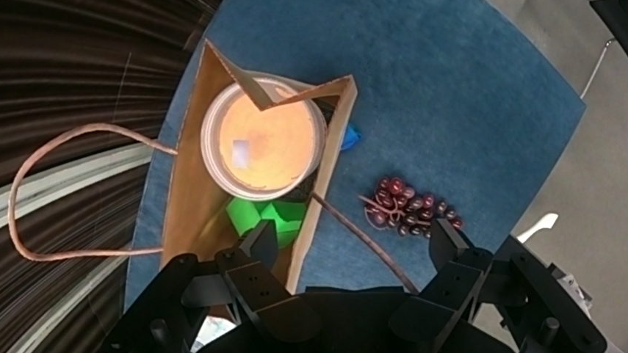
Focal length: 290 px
For the fingers to line up with the dark red grapes at x=414, y=225, the hand should shift 3.6 in right.
With respect to the gripper tips, the lateral displacement of the brown paper bag at x=187, y=228 is 5.7 in left.
Counting only the direction the gripper points, the dark red grapes at x=414, y=225 is ahead of the jaw tips by 9.9 in.
